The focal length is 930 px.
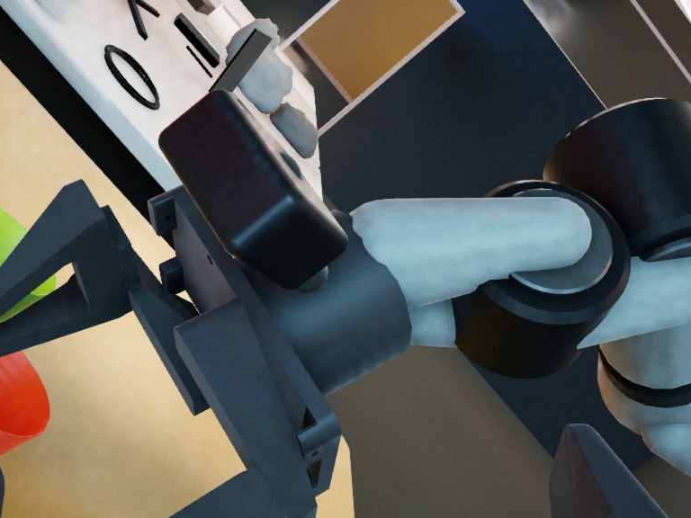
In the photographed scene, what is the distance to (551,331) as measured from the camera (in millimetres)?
309

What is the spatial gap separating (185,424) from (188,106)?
1.19 m

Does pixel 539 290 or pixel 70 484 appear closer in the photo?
pixel 539 290

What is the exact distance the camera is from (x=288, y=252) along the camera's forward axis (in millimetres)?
232

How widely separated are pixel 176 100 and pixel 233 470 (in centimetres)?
115.0

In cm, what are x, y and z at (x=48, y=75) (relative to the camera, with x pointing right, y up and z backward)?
(-52.3, 32.2, -161.7)

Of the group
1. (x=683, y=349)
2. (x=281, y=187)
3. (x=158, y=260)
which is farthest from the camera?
(x=158, y=260)

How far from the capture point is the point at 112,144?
1652 mm

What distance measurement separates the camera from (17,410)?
0.47 meters

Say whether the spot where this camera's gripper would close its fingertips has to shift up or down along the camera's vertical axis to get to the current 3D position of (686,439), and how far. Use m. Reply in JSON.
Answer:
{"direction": "down", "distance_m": 0.073}

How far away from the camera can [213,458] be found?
800 millimetres

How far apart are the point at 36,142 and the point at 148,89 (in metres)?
0.71

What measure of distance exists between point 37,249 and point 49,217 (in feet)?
0.04

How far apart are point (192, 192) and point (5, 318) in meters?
0.36

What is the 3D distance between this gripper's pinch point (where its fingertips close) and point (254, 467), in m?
0.14

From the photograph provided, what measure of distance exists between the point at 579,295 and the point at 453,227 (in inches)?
1.86

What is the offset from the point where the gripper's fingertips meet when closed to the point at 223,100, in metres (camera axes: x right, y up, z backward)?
(-0.021, 0.065, -0.106)

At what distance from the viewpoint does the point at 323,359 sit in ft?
0.98

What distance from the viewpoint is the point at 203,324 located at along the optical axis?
0.921 ft

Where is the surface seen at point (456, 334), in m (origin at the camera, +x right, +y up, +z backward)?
(0.041, -0.028, -0.343)

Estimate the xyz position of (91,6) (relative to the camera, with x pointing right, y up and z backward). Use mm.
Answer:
(-483, 480, -1748)

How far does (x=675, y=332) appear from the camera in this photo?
40.7cm

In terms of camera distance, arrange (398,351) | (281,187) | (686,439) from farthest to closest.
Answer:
(686,439)
(398,351)
(281,187)

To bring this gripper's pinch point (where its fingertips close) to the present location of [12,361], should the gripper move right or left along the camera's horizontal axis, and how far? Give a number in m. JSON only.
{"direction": "left", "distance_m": 0.162}

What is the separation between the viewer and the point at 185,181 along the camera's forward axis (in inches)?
8.92

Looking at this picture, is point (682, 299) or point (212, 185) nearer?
point (212, 185)

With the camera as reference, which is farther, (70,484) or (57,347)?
(57,347)
